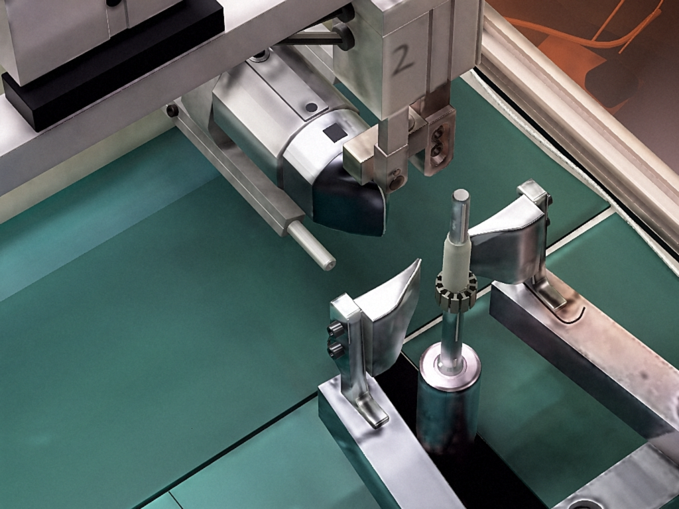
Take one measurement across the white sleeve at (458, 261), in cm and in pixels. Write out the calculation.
True size: about 1.1 cm
Endpoints: (443, 260), (469, 263)
Size in pixels = sqrt((469 - 443)^2 + (263 - 260)^2) = 26 px
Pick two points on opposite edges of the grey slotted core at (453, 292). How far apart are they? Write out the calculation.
True size: about 1.7 cm
Endpoints: (434, 292), (476, 292)
Size in pixels = 476 - 434 = 42 px
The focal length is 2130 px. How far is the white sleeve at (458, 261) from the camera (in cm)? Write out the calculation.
Depth = focal length * true size / size in pixels = 2130 * 1.1 / 26 = 90.1 cm
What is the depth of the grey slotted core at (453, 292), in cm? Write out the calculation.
Depth = focal length * true size / size in pixels = 2130 * 1.7 / 42 = 86.2 cm
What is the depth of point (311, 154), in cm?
90.9
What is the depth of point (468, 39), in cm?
76.9
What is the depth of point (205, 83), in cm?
95.6
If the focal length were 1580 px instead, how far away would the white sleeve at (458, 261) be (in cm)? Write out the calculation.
Depth = focal length * true size / size in pixels = 1580 * 1.1 / 26 = 66.8 cm
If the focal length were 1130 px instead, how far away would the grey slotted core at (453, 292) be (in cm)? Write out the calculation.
Depth = focal length * true size / size in pixels = 1130 * 1.7 / 42 = 45.7 cm
